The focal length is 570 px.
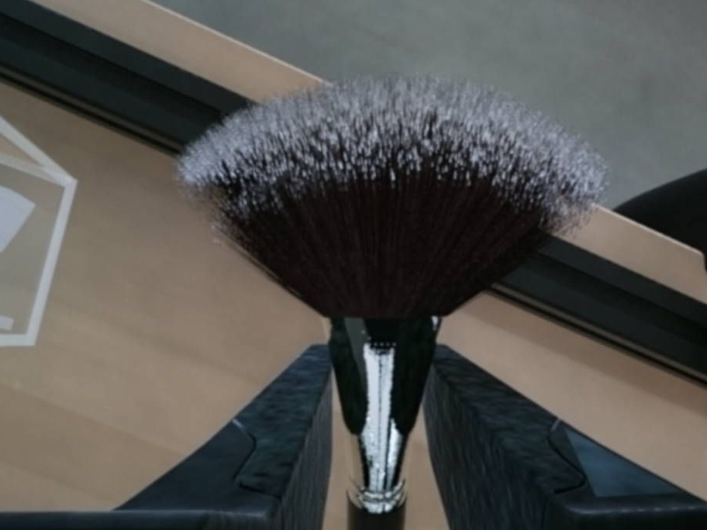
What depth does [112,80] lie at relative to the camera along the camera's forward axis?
155 millimetres

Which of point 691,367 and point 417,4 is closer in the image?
point 691,367

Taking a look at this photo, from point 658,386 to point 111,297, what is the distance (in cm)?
17.2

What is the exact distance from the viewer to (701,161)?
1.071 m

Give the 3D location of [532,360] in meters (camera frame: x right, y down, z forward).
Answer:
(0.056, 0.030, 0.181)

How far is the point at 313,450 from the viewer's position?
77 millimetres

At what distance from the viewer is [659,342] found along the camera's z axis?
167 mm

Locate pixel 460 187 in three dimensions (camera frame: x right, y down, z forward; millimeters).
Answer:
(14, -10, 78)

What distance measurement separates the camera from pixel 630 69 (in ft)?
3.514

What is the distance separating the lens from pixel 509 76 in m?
1.029

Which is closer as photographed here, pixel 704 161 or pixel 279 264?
pixel 279 264

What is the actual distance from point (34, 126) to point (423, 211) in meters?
0.136

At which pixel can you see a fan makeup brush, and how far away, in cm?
(389, 234), 8.0 cm

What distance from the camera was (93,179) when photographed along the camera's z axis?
0.545 ft

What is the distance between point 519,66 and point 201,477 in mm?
1092

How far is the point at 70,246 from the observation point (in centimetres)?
16.3

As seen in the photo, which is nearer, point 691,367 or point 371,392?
point 371,392

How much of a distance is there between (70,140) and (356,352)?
12.2 centimetres
